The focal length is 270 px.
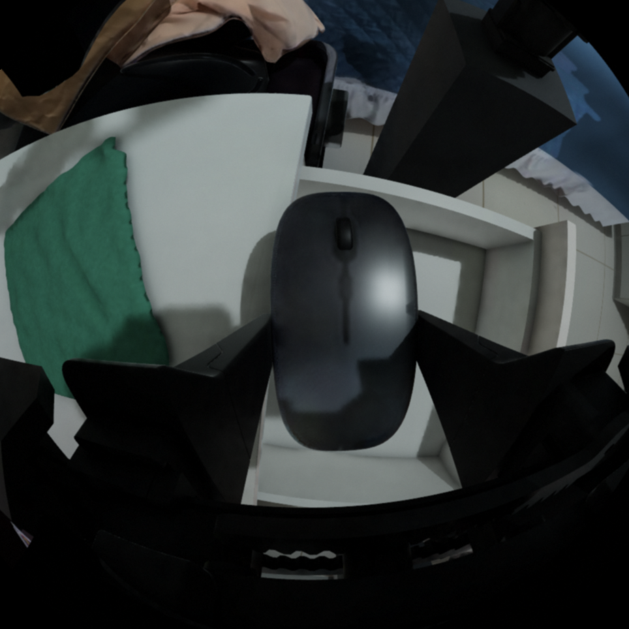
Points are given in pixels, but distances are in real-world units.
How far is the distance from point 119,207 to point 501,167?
43.0cm

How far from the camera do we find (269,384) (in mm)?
296

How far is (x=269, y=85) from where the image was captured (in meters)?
0.35

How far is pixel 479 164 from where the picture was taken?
0.945 feet

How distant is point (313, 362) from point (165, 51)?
442mm

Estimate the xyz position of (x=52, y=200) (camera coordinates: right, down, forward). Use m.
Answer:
(-0.207, -0.090, 0.129)

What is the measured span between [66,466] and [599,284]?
1763 mm

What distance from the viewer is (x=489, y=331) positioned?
0.856ft

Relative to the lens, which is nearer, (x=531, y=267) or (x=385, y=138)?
(x=531, y=267)

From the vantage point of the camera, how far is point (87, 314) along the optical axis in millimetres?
137

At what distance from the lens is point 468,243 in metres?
0.28

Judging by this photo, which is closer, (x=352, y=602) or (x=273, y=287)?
(x=352, y=602)

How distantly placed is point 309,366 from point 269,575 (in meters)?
1.59

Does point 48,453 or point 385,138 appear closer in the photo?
point 48,453

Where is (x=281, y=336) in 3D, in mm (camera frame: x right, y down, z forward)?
(-12, 8, 99)

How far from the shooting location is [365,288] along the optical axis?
96 millimetres

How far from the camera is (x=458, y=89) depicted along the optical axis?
0.16 meters

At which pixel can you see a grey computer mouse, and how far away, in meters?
[319, 314], 0.096 meters
